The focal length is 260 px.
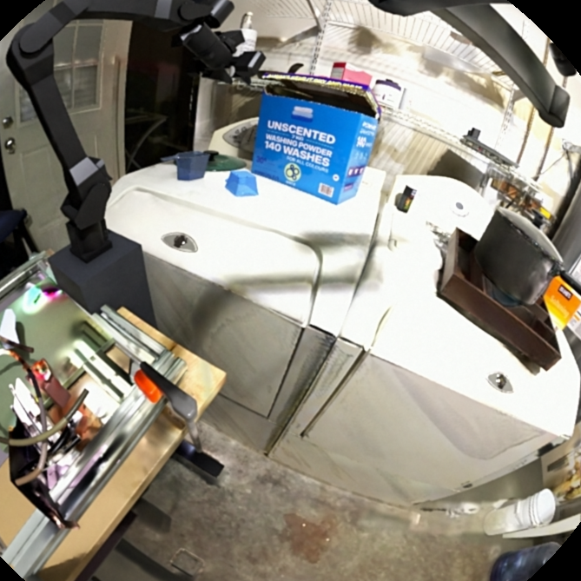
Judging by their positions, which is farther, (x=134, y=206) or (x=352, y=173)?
(x=352, y=173)

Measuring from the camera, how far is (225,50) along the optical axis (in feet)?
1.137

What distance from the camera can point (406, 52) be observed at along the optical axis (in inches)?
26.82

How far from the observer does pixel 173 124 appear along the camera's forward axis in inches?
73.34

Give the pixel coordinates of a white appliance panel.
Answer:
[412,234]

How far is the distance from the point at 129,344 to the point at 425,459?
720mm

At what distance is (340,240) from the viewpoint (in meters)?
0.494

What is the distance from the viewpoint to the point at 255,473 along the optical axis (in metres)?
0.854

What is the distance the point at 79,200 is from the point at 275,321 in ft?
1.277

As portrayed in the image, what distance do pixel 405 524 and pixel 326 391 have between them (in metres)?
0.956

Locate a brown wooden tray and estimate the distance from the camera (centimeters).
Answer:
(508, 317), 34.9 centimeters

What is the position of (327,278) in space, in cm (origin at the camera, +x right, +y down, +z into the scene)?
(6.5, -2.1, 45.3)

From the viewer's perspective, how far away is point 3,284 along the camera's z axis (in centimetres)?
31.9

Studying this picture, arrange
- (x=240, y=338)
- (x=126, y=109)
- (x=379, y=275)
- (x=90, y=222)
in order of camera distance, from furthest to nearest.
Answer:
(x=126, y=109), (x=240, y=338), (x=379, y=275), (x=90, y=222)

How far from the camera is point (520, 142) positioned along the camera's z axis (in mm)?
696

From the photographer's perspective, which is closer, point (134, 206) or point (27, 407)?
point (27, 407)

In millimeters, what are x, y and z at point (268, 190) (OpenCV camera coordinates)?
(-53, -254, 627)

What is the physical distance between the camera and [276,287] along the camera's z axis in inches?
17.48

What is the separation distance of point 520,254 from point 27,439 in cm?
72.3

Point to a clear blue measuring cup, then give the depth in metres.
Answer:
[199, 161], 0.576 metres

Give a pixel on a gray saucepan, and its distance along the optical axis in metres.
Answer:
(501, 259), 0.375 metres

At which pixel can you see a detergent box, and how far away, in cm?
(330, 126), 53.0 cm
